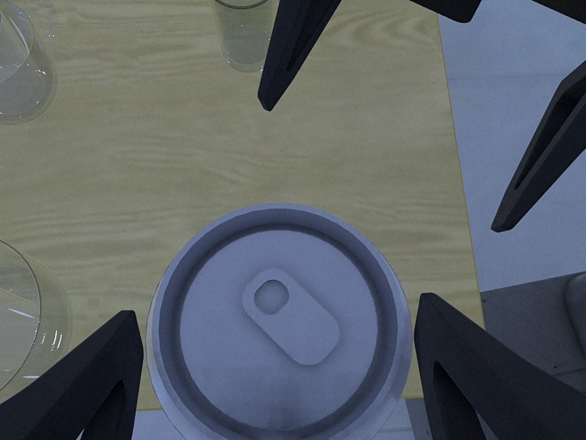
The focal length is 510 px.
Query: what is distance of pixel column 89, row 429 to the camera
Roughly is fine. Answer in a sentence.
Result: Pixel column 89, row 429 lies at roughly 0.10 meters from the camera.
Query: Identify the one closer to the camera: pixel column 579, row 314 or the beer can at column 290, row 359. Answer in a sentence.
Result: Between the beer can at column 290, row 359 and pixel column 579, row 314, the nearer to the camera turns out to be the beer can at column 290, row 359.
Query: What's the depth of pixel column 510, row 217 in this frame? Roughly is fine. Answer in a sentence.
Result: In camera coordinates, pixel column 510, row 217 has a depth of 0.16 meters.
Query: What's the depth of pixel column 400, row 395 in this frame? Roughly is fine. Answer in a sentence.
Result: The distance from the camera to pixel column 400, row 395 is 0.12 meters.
Query: Estimate the distance that separates the beer can at column 290, row 359 and pixel column 419, row 400. Roughly is fine. Answer in a sentence.
Result: The real-world distance between the beer can at column 290, row 359 and pixel column 419, row 400 is approximately 0.87 meters.
Query: please estimate depth for pixel column 340, row 252
Roughly is fine. Answer in a sentence.
Result: The z-distance from the camera to pixel column 340, row 252 is 0.12 meters.
Query: how far away is pixel column 280, row 438 from the camera in this shot
Roughly is fine. Answer in a sentence.
Result: Pixel column 280, row 438 has a depth from the camera of 0.11 meters.
Query: How far is pixel column 579, row 314 away from pixel column 510, row 217? Roughly is fine. Answer in a sentence.
Result: The distance separating pixel column 579, row 314 and pixel column 510, row 217 is roughly 0.82 meters.
